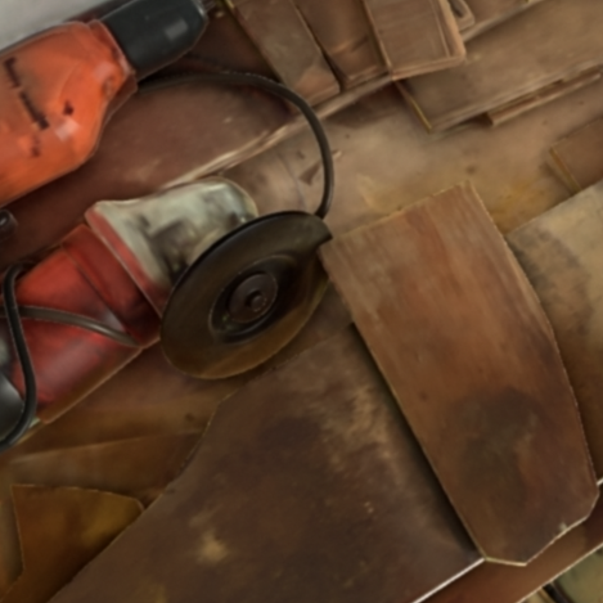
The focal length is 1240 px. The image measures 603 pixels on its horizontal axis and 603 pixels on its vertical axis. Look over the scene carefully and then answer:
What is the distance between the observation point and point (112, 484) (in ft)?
2.278

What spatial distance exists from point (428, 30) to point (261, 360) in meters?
0.214

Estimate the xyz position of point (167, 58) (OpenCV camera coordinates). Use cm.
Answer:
(-7.7, -14.0, 70.5)

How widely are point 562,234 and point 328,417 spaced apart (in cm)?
16.7

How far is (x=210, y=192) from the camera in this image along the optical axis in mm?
675

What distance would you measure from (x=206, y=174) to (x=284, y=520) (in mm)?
203

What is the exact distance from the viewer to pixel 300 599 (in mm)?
633

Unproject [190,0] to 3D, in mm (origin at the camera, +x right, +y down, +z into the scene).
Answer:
(-64, -172, 700)

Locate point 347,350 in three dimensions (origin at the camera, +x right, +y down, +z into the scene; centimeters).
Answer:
(2.5, 2.6, 67.2)

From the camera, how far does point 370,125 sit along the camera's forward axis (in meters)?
0.760

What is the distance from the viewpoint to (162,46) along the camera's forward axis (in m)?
0.697

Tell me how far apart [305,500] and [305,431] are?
35 mm

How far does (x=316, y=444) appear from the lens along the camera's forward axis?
65.6 cm

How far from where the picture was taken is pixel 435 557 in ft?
2.089

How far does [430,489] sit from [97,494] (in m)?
0.175

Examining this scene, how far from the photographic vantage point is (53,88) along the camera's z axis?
0.667 metres

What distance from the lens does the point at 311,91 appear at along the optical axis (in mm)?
714
